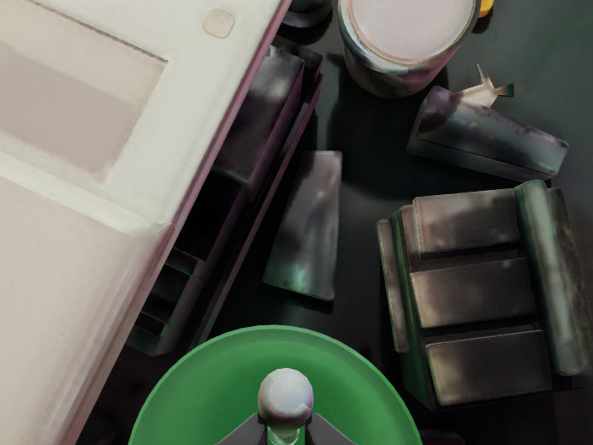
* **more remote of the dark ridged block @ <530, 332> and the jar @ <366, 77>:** The jar.
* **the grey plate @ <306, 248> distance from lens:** 33 centimeters.
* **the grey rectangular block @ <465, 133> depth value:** 31 centimeters.
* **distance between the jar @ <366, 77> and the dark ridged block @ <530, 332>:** 13 centimeters.
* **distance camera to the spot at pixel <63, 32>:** 20 centimeters.
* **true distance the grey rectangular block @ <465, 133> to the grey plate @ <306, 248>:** 8 centimeters.
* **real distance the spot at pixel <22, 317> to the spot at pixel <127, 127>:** 6 centimeters.
